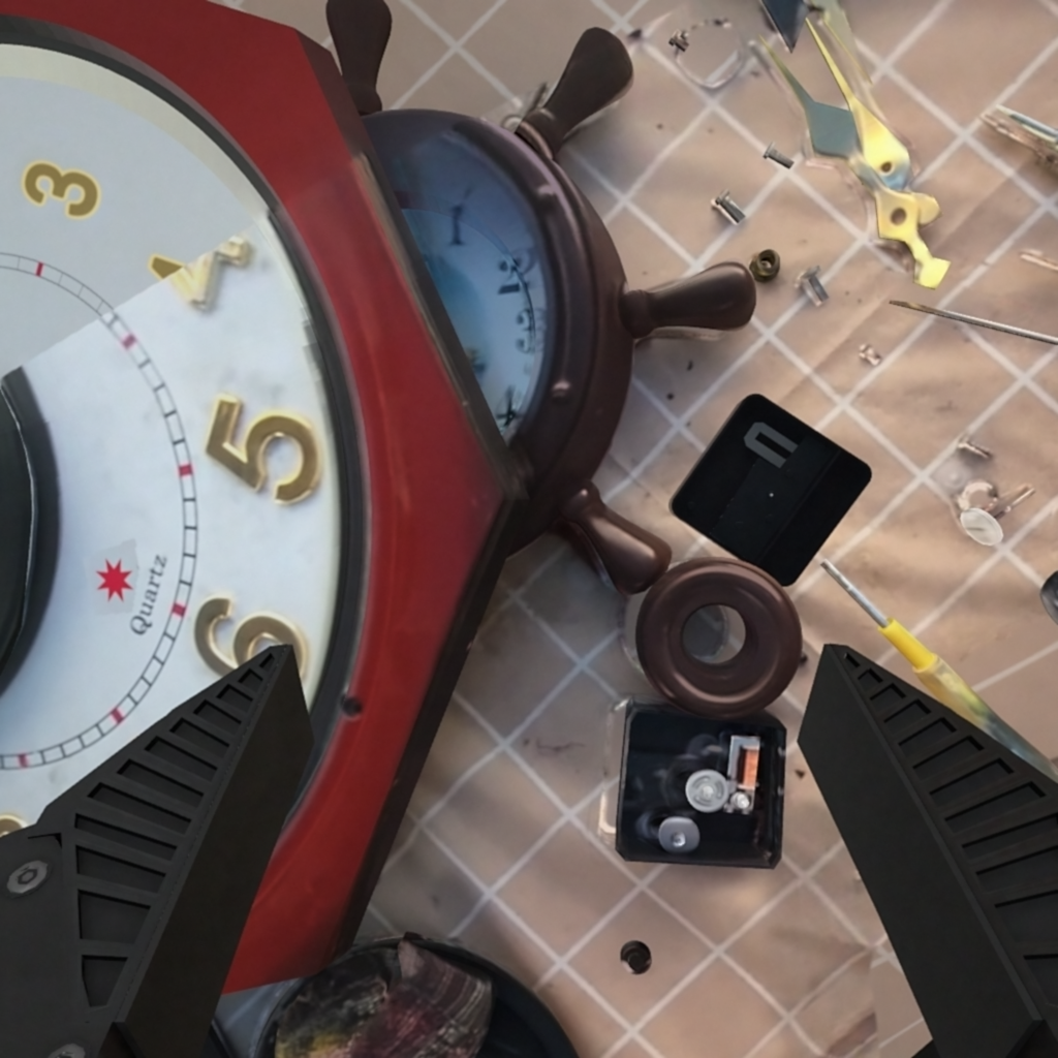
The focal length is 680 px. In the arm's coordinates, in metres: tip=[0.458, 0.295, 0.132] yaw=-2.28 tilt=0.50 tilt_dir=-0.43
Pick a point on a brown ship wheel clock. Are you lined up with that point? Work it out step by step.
Brown ship wheel clock: pixel (545, 254)
Spot straight below the gripper: (587, 564)
Gap right in the picture ≈ -0.014 m
Gap up in the picture ≈ 0.118 m
Picture right, in the arm's axes = (cos(yaw), sin(yaw)) = (cos(-2.28), sin(-2.28)) = (-0.651, -0.759)
Picture up, in the arm's axes = (-sin(yaw), cos(yaw)) = (0.759, -0.651)
Move = gap right * picture right + gap up * picture up = -0.014 * (-0.651, -0.759) + 0.118 * (0.759, -0.651) = (0.099, -0.066) m
Goal = tip + move = (0.458, 0.295) + (0.099, -0.066) = (0.557, 0.229) m
Length of the move = sqrt(0.099^2 + (-0.066)^2) = 0.119 m
Lined up (within 0.02 m)? 0.119 >= 0.02, so no
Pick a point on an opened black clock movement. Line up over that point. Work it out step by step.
Opened black clock movement: pixel (724, 768)
Spot straight below the gripper: (587, 564)
Gap right in the picture ≈ 0.056 m
Gap up in the picture ≈ -0.081 m
Picture right, in the arm's axes = (cos(yaw), sin(yaw)) = (cos(-2.28), sin(-2.28)) = (-0.651, -0.759)
Picture up, in the arm's axes = (-sin(yaw), cos(yaw)) = (0.759, -0.651)
Move = gap right * picture right + gap up * picture up = 0.056 * (-0.651, -0.759) + (-0.081) * (0.759, -0.651) = (-0.098, 0.010) m
Goal = tip + move = (0.458, 0.295) + (-0.098, 0.010) = (0.360, 0.305) m
Length of the move = sqrt((-0.098)^2 + 0.010^2) = 0.099 m
Lined up before the move (within 0.02 m)? 0.099 >= 0.02, so no
